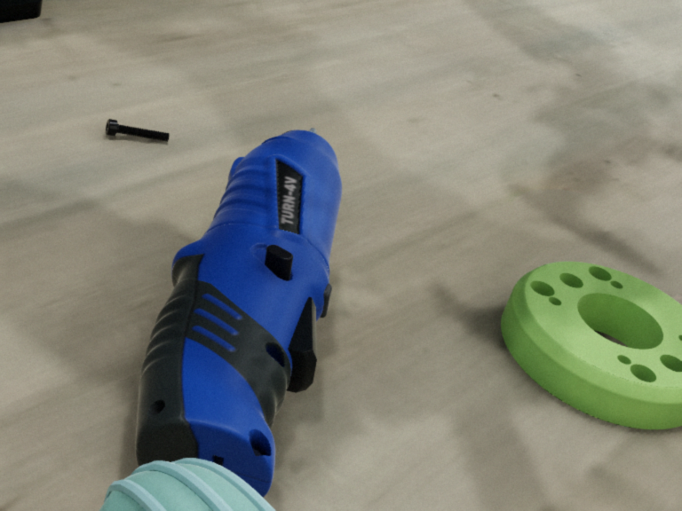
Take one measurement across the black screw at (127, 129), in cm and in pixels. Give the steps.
Physical size ≈ 3.0 cm
Edges: (105, 126), (169, 137)
Size in the image = √((169 − 105)² + (137 − 126)²) = 65 px
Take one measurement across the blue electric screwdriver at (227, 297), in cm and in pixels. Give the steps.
Physical size ≈ 5.2 cm
Edges: (172, 283), (317, 320)
Size in the image = √((317 − 172)² + (320 − 283)²) = 150 px
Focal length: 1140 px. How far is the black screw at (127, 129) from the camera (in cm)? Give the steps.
Distance = focal length × physical size / size in the image = 1140 × 3.0 / 65 = 52.6 cm
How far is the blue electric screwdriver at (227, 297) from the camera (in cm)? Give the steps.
Distance = focal length × physical size / size in the image = 1140 × 5.2 / 150 = 39.5 cm
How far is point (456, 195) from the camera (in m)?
0.57
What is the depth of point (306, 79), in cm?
63.8
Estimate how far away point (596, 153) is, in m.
0.66
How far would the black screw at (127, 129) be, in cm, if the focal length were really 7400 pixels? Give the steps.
Distance = focal length × physical size / size in the image = 7400 × 3.0 / 65 = 341.5 cm
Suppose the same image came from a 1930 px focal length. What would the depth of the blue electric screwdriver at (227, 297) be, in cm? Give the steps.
Distance = focal length × physical size / size in the image = 1930 × 5.2 / 150 = 66.9 cm
